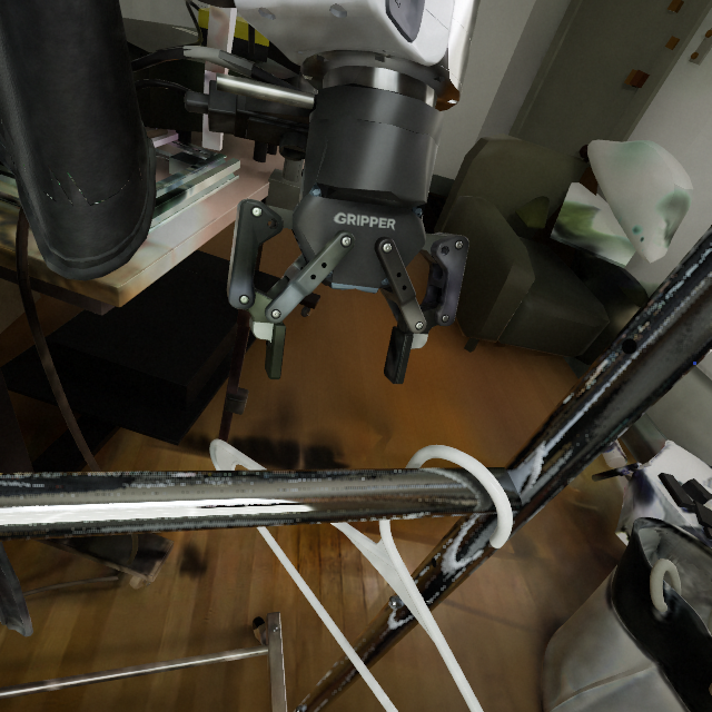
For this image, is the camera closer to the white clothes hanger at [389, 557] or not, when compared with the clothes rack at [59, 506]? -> no
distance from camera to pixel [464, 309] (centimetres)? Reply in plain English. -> The camera is 185 centimeters from pixel [464, 309].
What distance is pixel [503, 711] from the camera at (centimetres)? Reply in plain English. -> It's about 89 centimeters away.
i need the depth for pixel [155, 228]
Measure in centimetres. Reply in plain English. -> I'd say 50 centimeters.
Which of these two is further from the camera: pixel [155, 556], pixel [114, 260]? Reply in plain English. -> Pixel [155, 556] is more distant.
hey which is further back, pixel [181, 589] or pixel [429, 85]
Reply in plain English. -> The farther one is pixel [181, 589].
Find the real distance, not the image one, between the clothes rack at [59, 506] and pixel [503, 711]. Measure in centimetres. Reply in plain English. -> The distance is about 111 centimeters.
